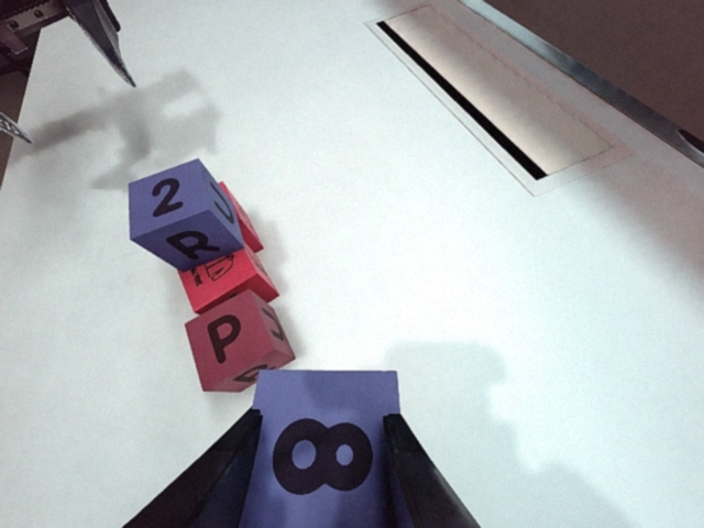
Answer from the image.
Q: What's the distance between the flat rectangular panel at [550, 139] and the red block at [228, 336]? (Unit: inches)
A: 14.4
Q: I'm curious how wide the purple block at [172, 208] is. (Unit: inches)
A: 2.9
Q: Which is the more faraway one, the purple block at [172, 208] or the flat rectangular panel?
A: flat rectangular panel
Q: How far away does the red block at [228, 336] sit from the point where this was shot? (Unit: inches)
A: 7.1
